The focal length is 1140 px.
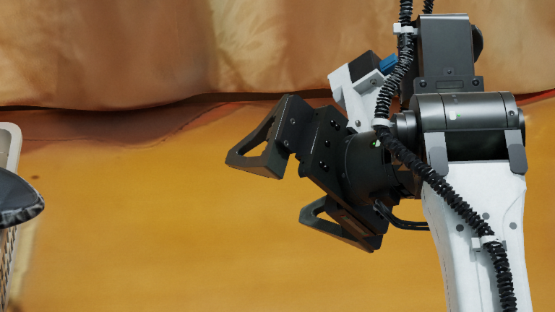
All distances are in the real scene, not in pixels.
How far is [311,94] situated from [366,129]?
2.004 feet

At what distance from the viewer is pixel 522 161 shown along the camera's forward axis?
0.738 meters

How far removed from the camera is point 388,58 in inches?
37.33

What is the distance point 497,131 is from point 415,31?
0.122m

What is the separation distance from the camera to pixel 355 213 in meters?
0.898

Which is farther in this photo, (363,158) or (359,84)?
(359,84)

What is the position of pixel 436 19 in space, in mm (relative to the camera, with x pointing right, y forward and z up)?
(115, 826, 99)

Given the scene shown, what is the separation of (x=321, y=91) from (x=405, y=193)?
673mm

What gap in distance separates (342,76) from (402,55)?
15.2 cm

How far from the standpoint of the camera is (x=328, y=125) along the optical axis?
0.886 metres

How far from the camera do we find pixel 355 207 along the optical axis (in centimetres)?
89.5

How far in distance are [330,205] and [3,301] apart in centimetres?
50.3

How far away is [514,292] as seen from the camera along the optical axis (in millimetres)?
703

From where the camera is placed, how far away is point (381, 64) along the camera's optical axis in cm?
94.7

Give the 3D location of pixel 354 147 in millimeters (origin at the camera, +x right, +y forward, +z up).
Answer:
(59, 877, 6)

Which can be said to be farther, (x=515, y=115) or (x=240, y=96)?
(x=240, y=96)

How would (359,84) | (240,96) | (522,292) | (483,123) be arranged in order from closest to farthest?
(522,292) < (483,123) < (359,84) < (240,96)

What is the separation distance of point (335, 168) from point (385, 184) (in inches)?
1.79

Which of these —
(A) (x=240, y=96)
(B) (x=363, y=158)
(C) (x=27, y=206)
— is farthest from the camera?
(A) (x=240, y=96)

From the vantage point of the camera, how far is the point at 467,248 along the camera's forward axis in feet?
2.346

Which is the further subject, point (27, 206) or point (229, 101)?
point (229, 101)

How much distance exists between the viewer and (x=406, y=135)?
0.761 metres

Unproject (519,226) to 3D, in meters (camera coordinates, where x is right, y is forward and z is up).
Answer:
(0.154, 0.725, -0.045)
